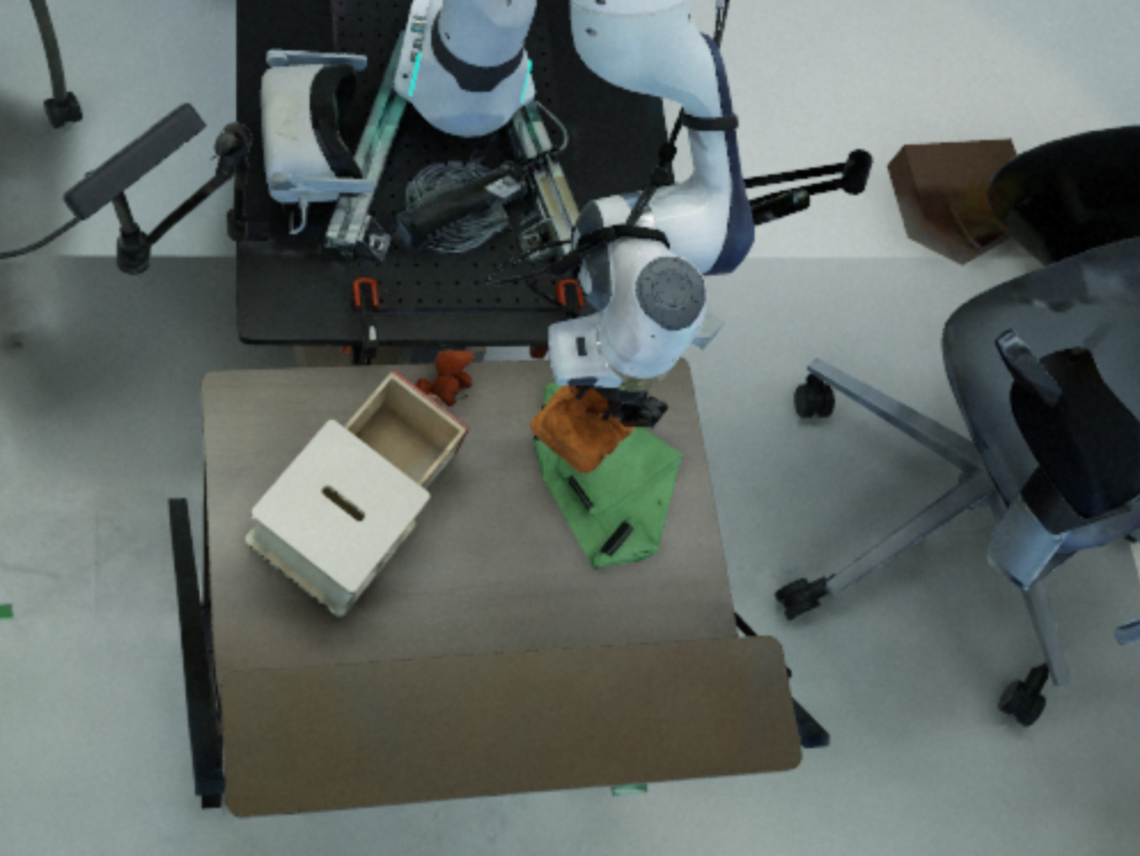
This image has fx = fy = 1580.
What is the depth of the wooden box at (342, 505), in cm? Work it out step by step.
Actual span ≈ 27.2 cm
Edge pixels: (286, 576), (431, 395)
Span in pixels = √((431 − 286)² + (576 − 395)²) = 232 px
Distance from the camera = focal length × actual span ÷ span in pixels = 1580 × 27.2 ÷ 232 = 185.2 cm
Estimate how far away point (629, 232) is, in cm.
153.9
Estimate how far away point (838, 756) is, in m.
2.61
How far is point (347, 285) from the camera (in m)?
2.02
